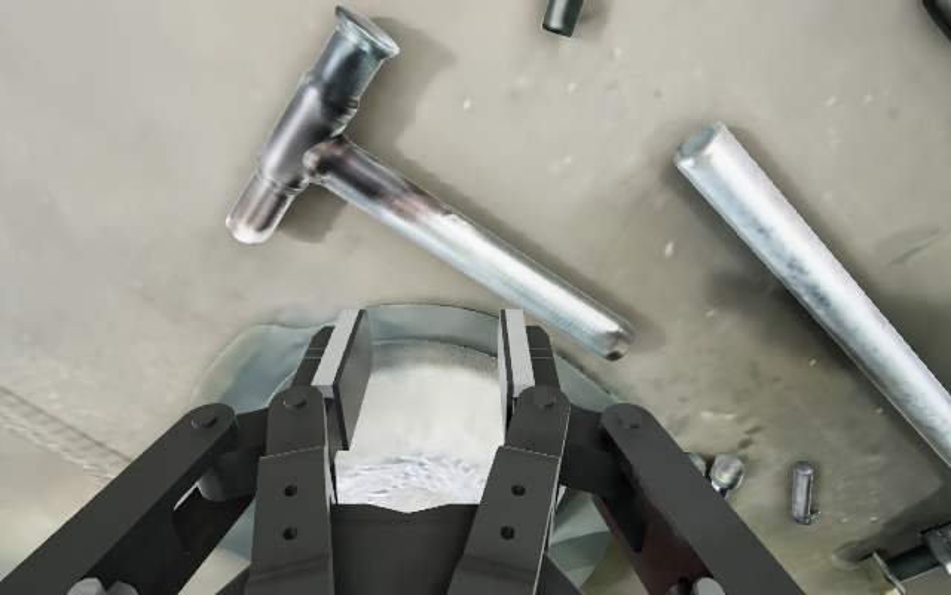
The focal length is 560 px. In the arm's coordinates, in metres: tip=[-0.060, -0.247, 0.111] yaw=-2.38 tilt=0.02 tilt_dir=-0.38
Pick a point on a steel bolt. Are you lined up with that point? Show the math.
Steel bolt: at (731, 475)
Where the gripper would land: (454, 187)
Gap right in the picture ≈ 0.179 m
Gap up in the picture ≈ -0.187 m
Picture right, in the arm's axes = (cos(yaw), sin(yaw)) = (cos(-2.38), sin(-2.38)) = (-0.724, -0.690)
Picture up, in the arm's axes = (-sin(yaw), cos(yaw)) = (0.690, -0.724)
Move = gap right * picture right + gap up * picture up = 0.179 * (-0.724, -0.690) + (-0.187) * (0.690, -0.724) = (-0.259, 0.012) m
Goal = tip + move = (-0.060, -0.247) + (-0.259, 0.012) = (-0.319, -0.235) m
Distance to move = sqrt((-0.259)^2 + 0.012^2) = 0.259 m
Lined up (within 0.02 m)? 0.259 >= 0.02, so no
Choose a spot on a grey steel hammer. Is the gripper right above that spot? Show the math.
Grey steel hammer: at (314, 142)
Where the gripper would land: (454, 187)
Gap right in the picture ≈ -0.062 m
Gap up in the picture ≈ 0.030 m
Picture right, in the arm's axes = (cos(yaw), sin(yaw)) = (cos(-2.38), sin(-2.38)) = (-0.724, -0.690)
Picture up, in the arm's axes = (-sin(yaw), cos(yaw)) = (0.690, -0.724)
Move = gap right * picture right + gap up * picture up = -0.062 * (-0.724, -0.690) + 0.030 * (0.690, -0.724) = (0.066, 0.021) m
Goal = tip + move = (-0.060, -0.247) + (0.066, 0.021) = (0.006, -0.226) m
Distance to move = sqrt(0.066^2 + 0.021^2) = 0.069 m
Lined up (within 0.02 m)? 0.069 >= 0.02, so no
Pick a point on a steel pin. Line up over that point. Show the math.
Steel pin: at (803, 488)
Where the gripper would land: (454, 187)
Gap right in the picture ≈ 0.236 m
Gap up in the picture ≈ -0.210 m
Picture right, in the arm's axes = (cos(yaw), sin(yaw)) = (cos(-2.38), sin(-2.38)) = (-0.724, -0.690)
Picture up, in the arm's axes = (-sin(yaw), cos(yaw)) = (0.690, -0.724)
Move = gap right * picture right + gap up * picture up = 0.236 * (-0.724, -0.690) + (-0.210) * (0.690, -0.724) = (-0.316, -0.011) m
Goal = tip + move = (-0.060, -0.247) + (-0.316, -0.011) = (-0.376, -0.258) m
Distance to move = sqrt((-0.316)^2 + (-0.011)^2) = 0.316 m
Lined up before the move (within 0.02 m)? 0.316 >= 0.02, so no
